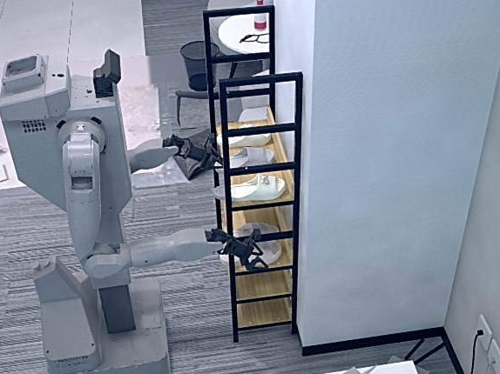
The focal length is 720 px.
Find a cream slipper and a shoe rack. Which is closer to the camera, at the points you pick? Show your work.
Cream slipper: pixel (274, 184), depth: about 292.0 cm
Shoe rack: pixel (270, 291), depth: about 328.0 cm
Depths: 292.0 < 328.0
Closer: cream slipper
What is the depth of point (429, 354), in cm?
322.9
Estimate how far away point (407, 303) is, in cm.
327.3
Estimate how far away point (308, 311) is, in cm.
319.1
